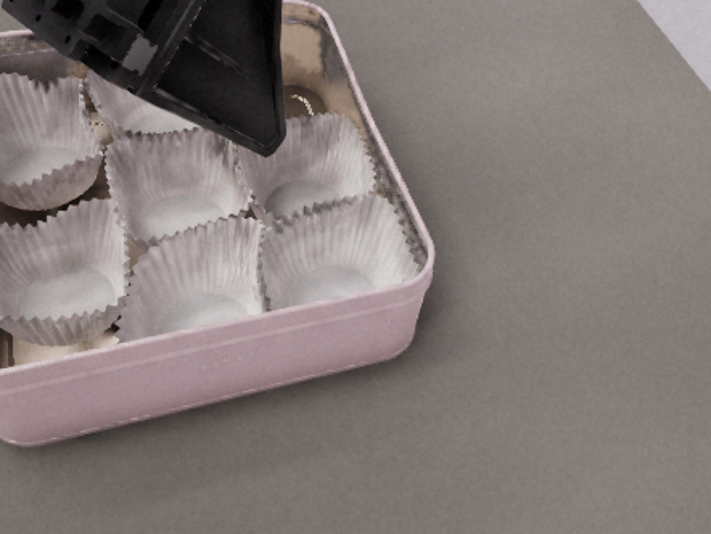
Along the camera's viewing axis, the white paper cup at pixel [32, 259] is 33.1 cm out.
The spot at [2, 132] appears at a camera distance of 37.0 cm.
In the real scene, the spot at [55, 195] and the white paper cup at pixel [32, 259] are separated by 3.4 cm, point to point.
The spot at [158, 248] lies at roughly 31.7 cm from the camera.
